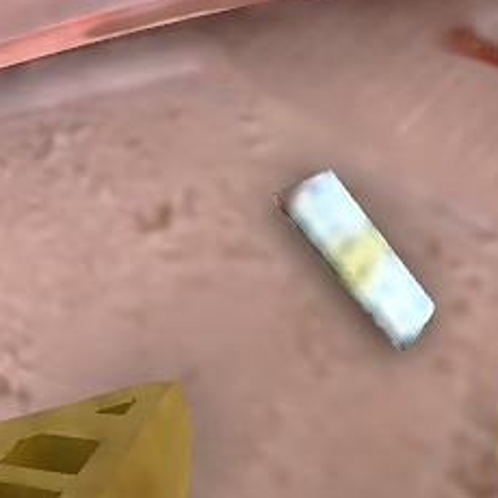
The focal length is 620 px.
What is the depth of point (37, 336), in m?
0.13
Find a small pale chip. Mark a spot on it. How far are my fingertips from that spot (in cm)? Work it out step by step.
Where the fingertips would meet: pixel (343, 402), depth: about 9.2 cm
Small pale chip: pixel (323, 193), depth: about 13.1 cm
Ahead = object depth - fingertip depth = 13.1 - 9.2 = 3.9 cm
Right of the fingertips: about -0.4 cm
Down from the fingertips: about -3.1 cm
Straight-line distance = sqrt(ahead^2 + right^2 + down^2) = sqrt(3.9^2 + (-0.4)^2 + (-3.1)^2) = 5.0 cm
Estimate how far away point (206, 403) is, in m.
0.12
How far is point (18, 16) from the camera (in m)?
0.11
